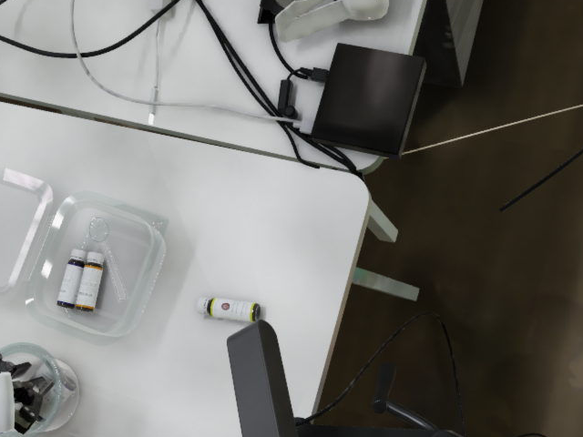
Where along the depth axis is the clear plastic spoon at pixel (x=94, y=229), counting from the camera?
about 1.21m
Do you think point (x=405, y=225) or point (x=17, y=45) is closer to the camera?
point (x=17, y=45)
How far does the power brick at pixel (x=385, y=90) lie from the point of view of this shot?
about 1.13m
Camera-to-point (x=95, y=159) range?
about 1.24m
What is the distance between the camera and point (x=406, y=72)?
about 1.13m
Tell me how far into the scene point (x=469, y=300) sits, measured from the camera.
about 1.78m
